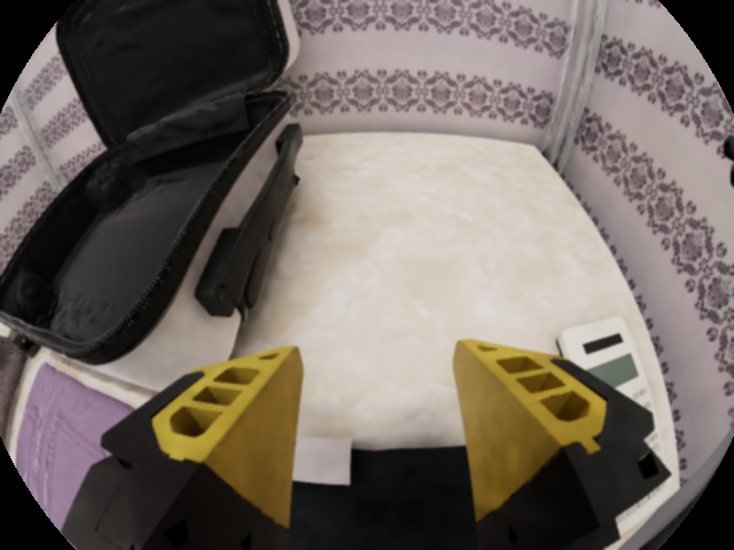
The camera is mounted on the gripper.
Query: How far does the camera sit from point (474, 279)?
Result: 0.216 metres
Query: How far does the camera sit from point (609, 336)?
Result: 0.159 metres
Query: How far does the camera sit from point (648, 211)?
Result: 0.205 metres
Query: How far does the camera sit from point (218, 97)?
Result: 0.267 metres
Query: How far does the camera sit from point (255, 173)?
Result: 0.189 metres
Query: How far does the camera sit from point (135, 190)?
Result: 0.330 metres
